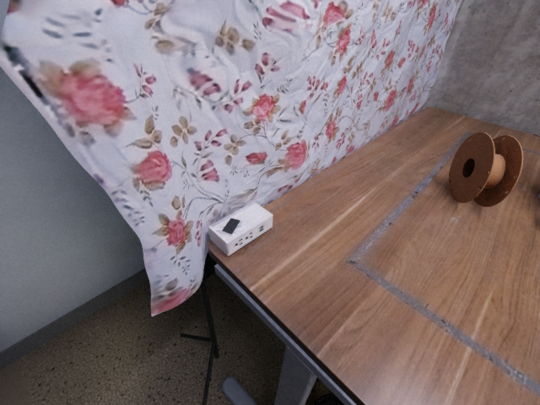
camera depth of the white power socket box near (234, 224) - 60 centimetres
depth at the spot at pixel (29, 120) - 82 centimetres
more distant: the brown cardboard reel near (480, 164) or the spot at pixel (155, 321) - the spot at pixel (155, 321)
